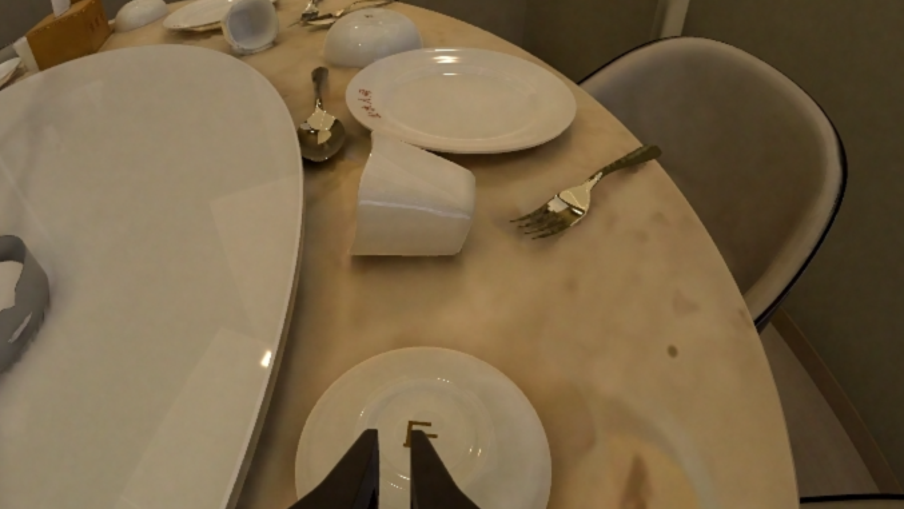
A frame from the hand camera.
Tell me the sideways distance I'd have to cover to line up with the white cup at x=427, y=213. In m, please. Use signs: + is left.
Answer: -0.013
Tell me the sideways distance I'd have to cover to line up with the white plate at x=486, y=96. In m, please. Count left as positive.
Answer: -0.074
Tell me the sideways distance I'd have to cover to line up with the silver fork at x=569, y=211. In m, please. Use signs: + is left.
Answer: -0.114
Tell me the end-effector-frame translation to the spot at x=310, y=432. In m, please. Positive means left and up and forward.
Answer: 0.038, -0.047, 0.060
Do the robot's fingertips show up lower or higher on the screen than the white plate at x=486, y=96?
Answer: lower
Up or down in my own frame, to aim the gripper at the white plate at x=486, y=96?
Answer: up
